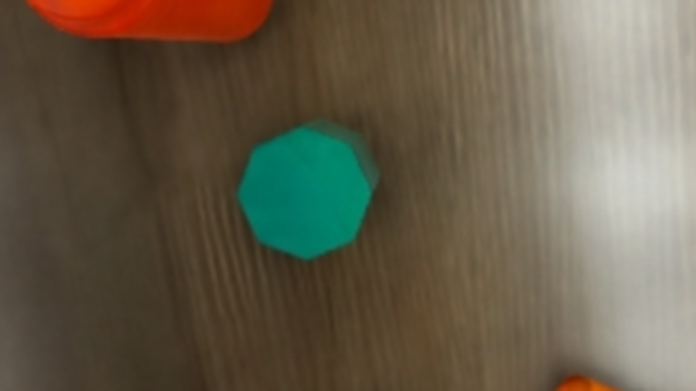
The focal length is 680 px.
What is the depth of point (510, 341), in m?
0.25
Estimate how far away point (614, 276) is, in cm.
24.6
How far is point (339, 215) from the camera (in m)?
0.20
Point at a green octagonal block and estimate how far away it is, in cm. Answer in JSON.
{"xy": [303, 205], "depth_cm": 20.0}
